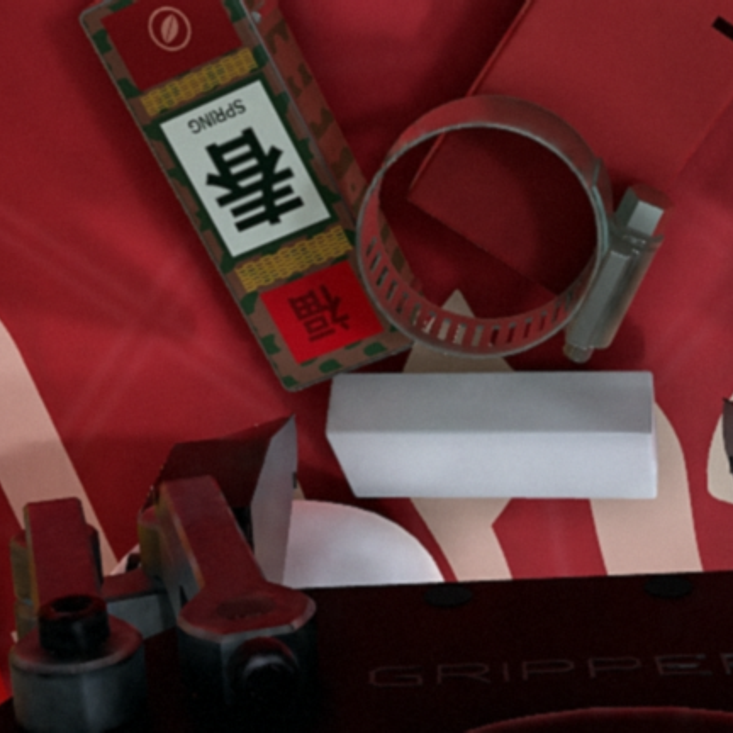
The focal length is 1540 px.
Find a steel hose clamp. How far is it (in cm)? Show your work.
Position in the image: (587, 307)
Edges: (444, 352), (564, 119)
Span in the image = √((564 - 444)² + (352 - 119)²) = 262 px
Physical span ≈ 3.8 cm
Distance = focal length · physical span / span in the image = 1540 · 3.8 / 262 = 22.3 cm
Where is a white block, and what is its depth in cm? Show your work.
Position in the image: (609, 414)
Edges: (325, 435), (656, 435)
Span in the image = 656 - 325 = 331 px
Physical span ≈ 5.1 cm
Distance = focal length · physical span / span in the image = 1540 · 5.1 / 331 = 23.7 cm
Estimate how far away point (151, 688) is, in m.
0.125
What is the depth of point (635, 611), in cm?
13.6
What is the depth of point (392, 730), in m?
0.116
